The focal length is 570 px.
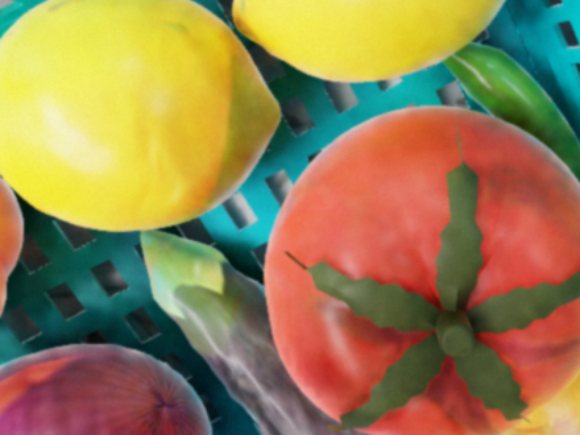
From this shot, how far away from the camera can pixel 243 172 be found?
134 mm

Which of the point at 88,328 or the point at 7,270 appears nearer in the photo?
the point at 7,270

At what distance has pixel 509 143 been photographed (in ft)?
0.352

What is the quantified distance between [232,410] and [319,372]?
0.089 meters

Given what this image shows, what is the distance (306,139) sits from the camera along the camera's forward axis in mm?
162

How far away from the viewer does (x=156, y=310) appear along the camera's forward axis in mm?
181

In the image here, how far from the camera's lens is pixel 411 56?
0.111 meters

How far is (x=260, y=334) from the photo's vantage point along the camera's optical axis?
15.7 centimetres

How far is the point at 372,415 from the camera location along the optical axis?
0.350ft

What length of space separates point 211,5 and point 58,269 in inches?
3.33

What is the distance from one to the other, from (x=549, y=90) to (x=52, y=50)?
12.2 cm

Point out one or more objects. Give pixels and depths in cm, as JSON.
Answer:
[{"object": "yellow lemon", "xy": [83, 90], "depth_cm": 11.4}, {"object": "red tomato", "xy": [418, 245], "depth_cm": 9.9}]

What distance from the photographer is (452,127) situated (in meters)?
0.109

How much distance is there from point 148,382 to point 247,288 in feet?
0.104

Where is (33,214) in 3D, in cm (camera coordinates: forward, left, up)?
(17.5, 6.6, 0.2)

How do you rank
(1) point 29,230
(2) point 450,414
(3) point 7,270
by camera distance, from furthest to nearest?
(1) point 29,230
(3) point 7,270
(2) point 450,414

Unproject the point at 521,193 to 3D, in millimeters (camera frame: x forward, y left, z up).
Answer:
(99, -43, 4)
